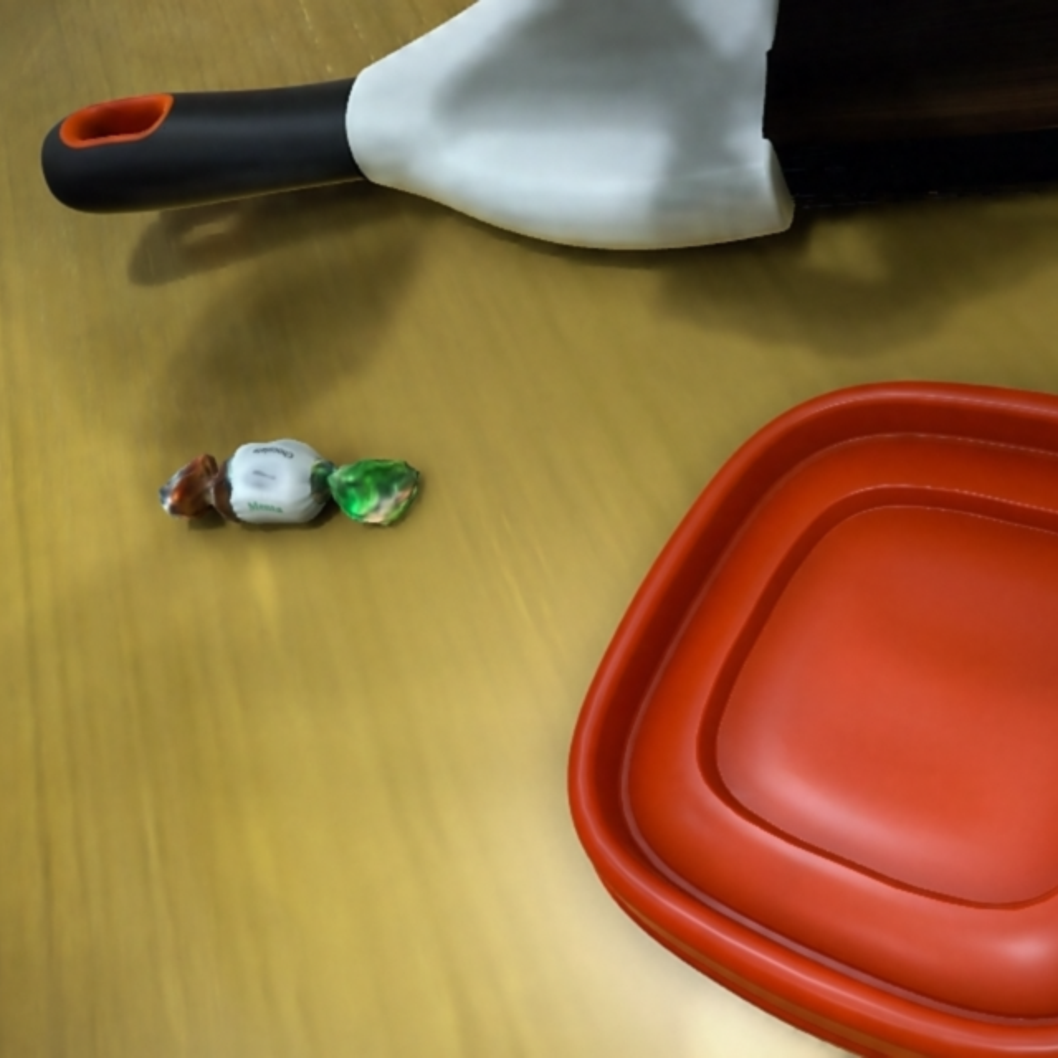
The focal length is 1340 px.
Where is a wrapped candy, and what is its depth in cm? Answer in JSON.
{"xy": [367, 488], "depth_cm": 30.0}
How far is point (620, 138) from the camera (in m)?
0.30
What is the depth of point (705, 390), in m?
0.28
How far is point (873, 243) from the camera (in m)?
0.29
